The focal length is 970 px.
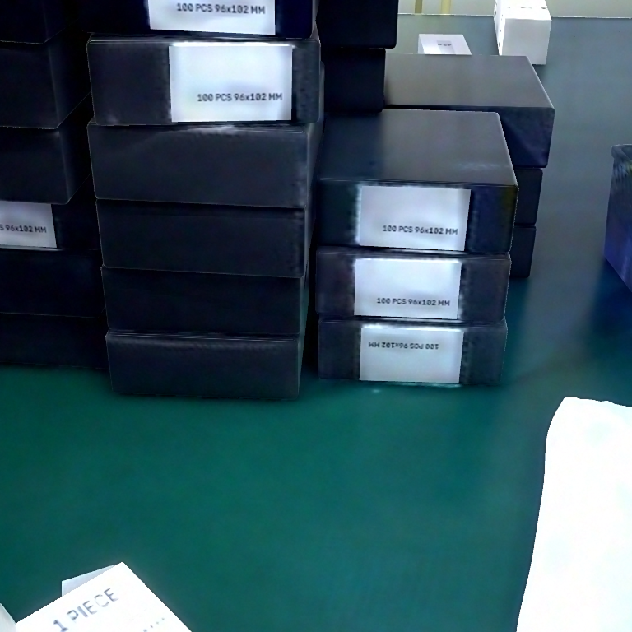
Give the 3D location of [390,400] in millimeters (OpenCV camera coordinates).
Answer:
(38, 43, 499)

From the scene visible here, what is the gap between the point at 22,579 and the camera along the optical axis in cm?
39.4

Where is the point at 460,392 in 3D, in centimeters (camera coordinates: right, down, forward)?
(7.5, 4.0, 50.6)

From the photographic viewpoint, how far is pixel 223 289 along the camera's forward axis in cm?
46.8

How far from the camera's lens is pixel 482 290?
48.4cm

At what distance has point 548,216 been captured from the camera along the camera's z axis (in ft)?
2.24

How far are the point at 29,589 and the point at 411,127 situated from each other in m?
0.30

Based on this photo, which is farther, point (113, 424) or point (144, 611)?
point (113, 424)

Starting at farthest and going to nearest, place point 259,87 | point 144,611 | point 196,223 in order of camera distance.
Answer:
point 196,223
point 259,87
point 144,611

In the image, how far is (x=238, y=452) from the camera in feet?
1.52

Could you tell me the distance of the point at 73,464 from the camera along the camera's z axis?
45.4cm

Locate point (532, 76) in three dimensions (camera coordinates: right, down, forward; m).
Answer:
(0.132, -0.146, 0.595)

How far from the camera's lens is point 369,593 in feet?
1.28

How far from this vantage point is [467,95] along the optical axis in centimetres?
56.6

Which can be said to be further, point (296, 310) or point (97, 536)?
point (296, 310)

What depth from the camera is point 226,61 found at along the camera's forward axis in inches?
15.79

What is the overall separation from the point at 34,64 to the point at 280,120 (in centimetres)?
10.3

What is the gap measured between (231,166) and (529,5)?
2.223 feet

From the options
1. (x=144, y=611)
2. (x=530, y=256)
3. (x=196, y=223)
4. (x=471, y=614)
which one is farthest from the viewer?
(x=530, y=256)

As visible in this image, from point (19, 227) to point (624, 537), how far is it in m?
0.31

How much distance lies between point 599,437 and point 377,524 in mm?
107

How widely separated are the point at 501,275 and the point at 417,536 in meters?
0.14

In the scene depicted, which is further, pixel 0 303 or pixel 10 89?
pixel 0 303
